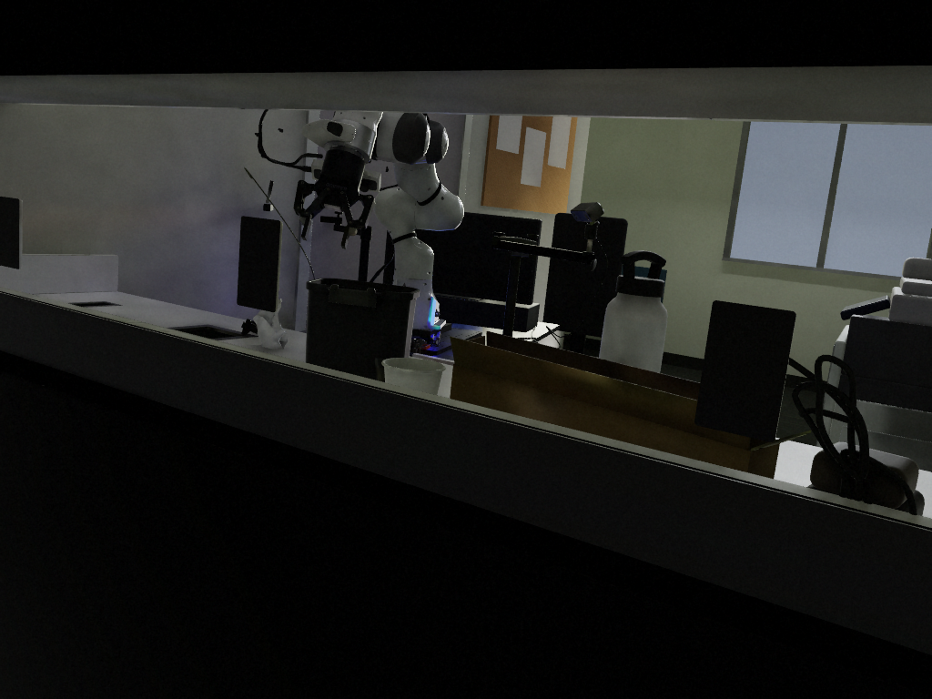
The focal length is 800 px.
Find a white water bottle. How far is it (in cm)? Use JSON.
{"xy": [626, 312], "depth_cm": 115.6}
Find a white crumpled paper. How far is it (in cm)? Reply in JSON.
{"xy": [266, 319], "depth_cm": 164.0}
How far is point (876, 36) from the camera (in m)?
0.629
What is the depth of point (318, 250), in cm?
289.8
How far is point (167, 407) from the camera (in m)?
1.156
